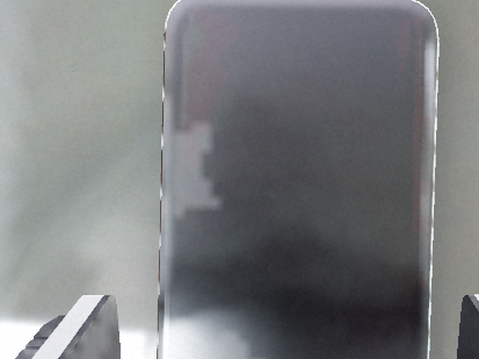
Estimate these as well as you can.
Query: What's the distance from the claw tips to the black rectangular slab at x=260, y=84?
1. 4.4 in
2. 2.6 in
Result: 2
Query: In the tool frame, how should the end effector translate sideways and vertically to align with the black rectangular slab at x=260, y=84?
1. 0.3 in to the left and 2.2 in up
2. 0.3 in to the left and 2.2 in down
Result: 1
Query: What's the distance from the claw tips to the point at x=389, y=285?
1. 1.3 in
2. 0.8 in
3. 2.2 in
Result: 1
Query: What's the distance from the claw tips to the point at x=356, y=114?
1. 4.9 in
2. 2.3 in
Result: 2
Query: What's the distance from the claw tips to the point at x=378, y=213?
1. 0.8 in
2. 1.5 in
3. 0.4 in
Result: 2
